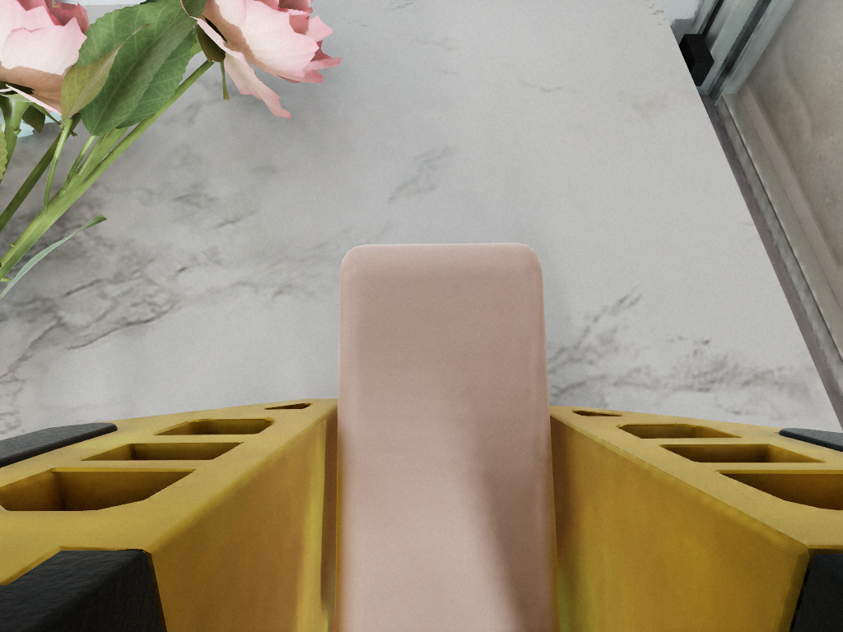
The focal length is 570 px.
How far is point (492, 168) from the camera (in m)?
0.252
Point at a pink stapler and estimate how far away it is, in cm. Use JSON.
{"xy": [461, 376], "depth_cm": 6.5}
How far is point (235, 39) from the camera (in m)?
0.205
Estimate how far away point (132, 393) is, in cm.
19.9
